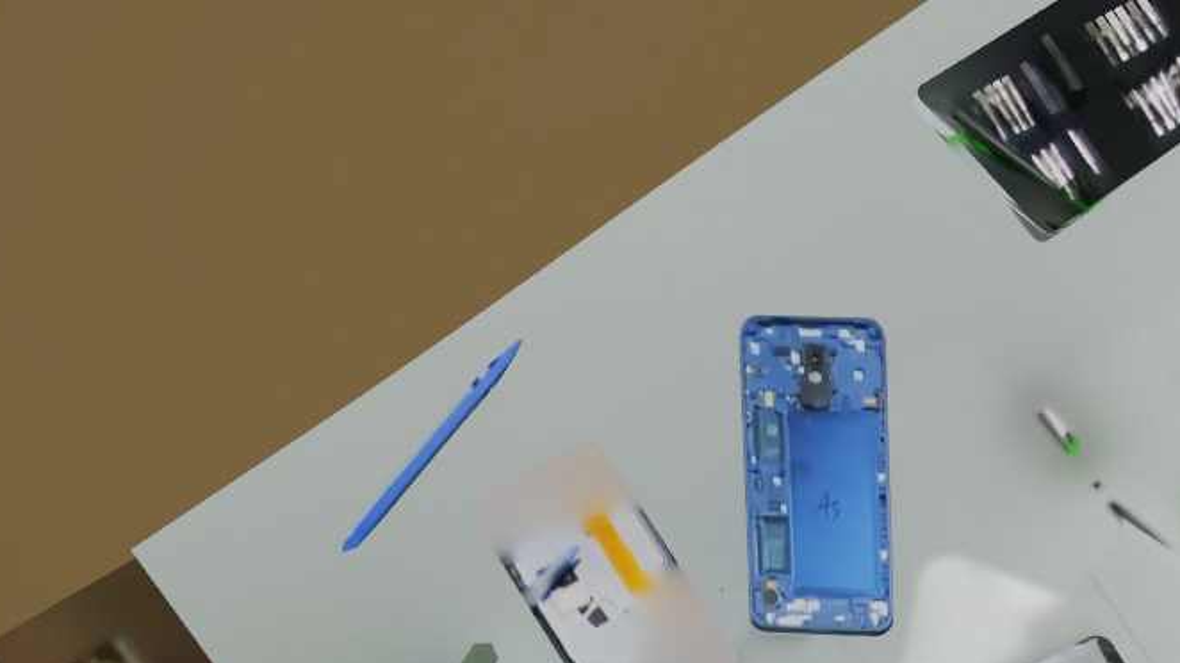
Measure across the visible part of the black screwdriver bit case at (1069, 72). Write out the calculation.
Physical size ≈ 10.9 cm
Edges: (1030, 17), (1141, 174)
Size in pixels = √((1141 − 1030)² + (174 − 17)²) = 192 px
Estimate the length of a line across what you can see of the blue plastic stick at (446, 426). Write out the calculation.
Physical size ≈ 15.5 cm
Edges: (342, 551), (522, 337)
Size in pixels = √((522 − 342)² + (551 − 337)²) = 280 px
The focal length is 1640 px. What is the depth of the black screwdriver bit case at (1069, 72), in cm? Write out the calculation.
Depth = focal length × physical size ÷ size in pixels = 1640 × 10.9 ÷ 192 = 93.1 cm
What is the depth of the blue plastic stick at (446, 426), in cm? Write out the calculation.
Depth = focal length × physical size ÷ size in pixels = 1640 × 15.5 ÷ 280 = 90.8 cm
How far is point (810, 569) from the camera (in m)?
0.867
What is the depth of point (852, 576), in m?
0.864
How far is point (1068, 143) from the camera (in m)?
0.899
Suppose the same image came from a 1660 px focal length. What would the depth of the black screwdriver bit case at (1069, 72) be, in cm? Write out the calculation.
Depth = focal length × physical size ÷ size in pixels = 1660 × 10.9 ÷ 192 = 94.2 cm
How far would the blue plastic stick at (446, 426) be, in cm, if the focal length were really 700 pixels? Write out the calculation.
Depth = focal length × physical size ÷ size in pixels = 700 × 15.5 ÷ 280 = 38.8 cm
